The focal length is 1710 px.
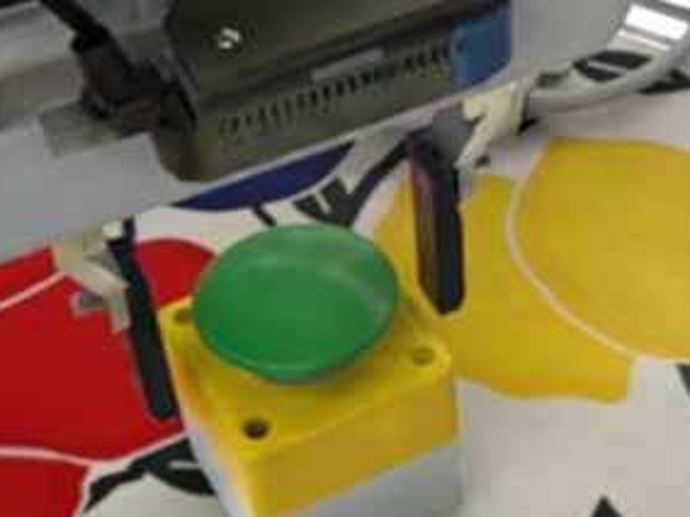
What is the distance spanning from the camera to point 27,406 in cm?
59.1

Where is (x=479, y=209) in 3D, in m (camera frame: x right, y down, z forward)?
(0.050, -0.018, 0.639)

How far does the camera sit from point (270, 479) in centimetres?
48.8

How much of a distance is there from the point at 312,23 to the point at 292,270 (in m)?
0.133

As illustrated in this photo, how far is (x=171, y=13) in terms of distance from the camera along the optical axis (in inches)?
14.82

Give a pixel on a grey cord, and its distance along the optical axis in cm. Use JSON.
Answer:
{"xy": [642, 76], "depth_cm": 66.4}

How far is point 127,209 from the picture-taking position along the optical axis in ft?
1.404

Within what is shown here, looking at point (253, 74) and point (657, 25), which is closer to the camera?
point (253, 74)

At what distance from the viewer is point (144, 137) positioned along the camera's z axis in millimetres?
415

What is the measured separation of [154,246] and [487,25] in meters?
0.288

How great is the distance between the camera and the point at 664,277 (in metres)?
0.604

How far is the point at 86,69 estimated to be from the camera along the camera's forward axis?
1.161ft

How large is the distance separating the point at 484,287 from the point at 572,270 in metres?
0.032

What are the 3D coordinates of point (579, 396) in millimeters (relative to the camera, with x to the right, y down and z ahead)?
(78, 46, 568)

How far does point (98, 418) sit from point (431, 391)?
14.1cm

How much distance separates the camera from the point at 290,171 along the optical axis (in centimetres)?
66.7
